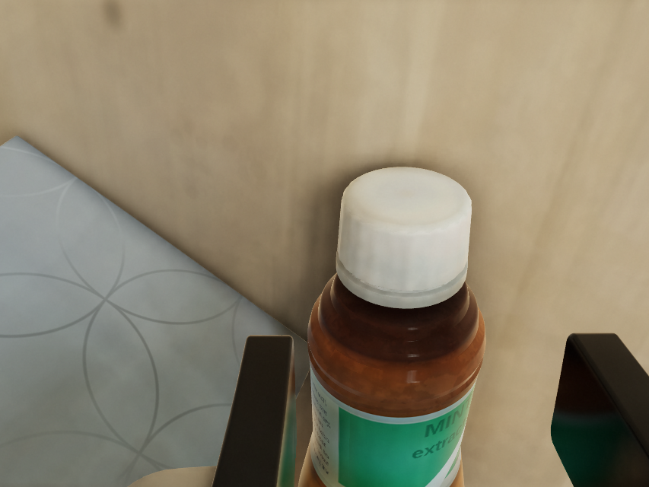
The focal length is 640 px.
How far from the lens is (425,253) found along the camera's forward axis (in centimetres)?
12.8

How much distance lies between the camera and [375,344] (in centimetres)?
13.9

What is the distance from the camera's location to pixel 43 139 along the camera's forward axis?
0.187 meters

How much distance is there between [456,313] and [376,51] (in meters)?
0.061

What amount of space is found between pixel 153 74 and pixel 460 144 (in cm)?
7.9

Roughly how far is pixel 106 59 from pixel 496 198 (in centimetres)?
10.4

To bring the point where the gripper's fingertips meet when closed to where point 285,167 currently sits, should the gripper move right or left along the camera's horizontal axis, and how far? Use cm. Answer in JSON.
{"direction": "left", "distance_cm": 2.7}

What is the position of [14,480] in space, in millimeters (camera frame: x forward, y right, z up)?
(138, -67, -51)

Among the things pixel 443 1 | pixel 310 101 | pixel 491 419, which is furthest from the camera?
pixel 491 419

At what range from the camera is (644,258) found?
151 mm

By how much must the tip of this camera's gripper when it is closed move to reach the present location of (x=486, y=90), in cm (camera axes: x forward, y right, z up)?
(3.3, 1.8, 5.6)

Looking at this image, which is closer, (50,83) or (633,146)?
(633,146)

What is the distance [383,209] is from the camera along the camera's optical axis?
131mm

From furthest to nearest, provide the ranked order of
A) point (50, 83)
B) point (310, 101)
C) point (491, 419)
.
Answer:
point (491, 419)
point (50, 83)
point (310, 101)

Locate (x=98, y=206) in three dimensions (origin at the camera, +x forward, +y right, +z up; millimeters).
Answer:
(189, -67, 11)

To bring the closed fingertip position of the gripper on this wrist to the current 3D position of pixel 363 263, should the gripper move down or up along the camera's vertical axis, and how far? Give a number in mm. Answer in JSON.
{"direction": "up", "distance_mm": 18}

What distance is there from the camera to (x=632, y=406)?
0.081 meters

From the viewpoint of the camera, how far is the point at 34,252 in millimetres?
170

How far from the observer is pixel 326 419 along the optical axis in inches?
6.23

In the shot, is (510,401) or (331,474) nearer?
(331,474)

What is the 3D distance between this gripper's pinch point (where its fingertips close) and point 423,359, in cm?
3.4

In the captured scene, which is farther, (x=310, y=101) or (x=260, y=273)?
(x=260, y=273)

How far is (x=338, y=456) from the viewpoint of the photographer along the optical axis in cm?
16.2

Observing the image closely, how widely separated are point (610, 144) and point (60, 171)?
0.149 metres

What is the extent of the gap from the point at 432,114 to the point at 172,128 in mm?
70

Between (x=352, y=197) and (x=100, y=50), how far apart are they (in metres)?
0.079

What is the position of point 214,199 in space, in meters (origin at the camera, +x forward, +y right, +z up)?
(0.181, -0.031, 0.012)
